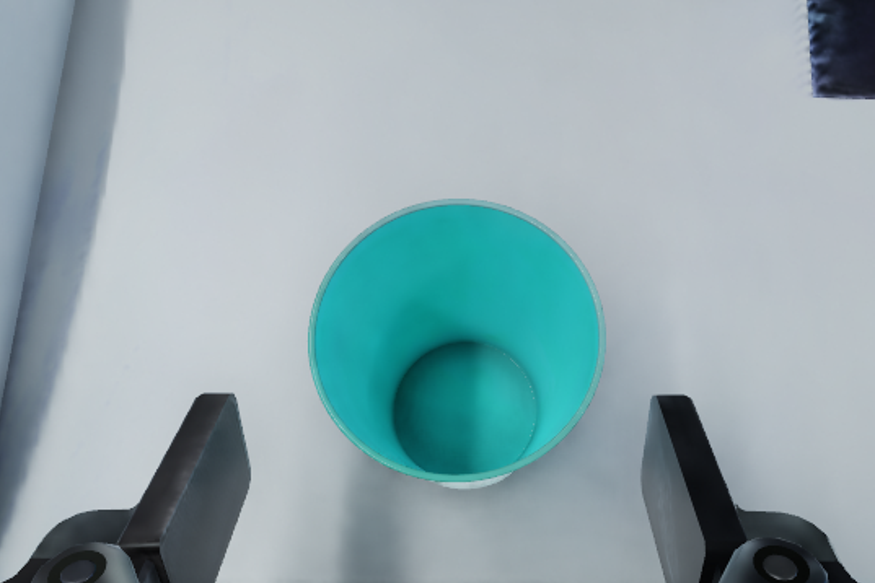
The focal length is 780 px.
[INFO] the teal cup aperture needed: 4.9cm.
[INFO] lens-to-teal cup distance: 19.3cm.
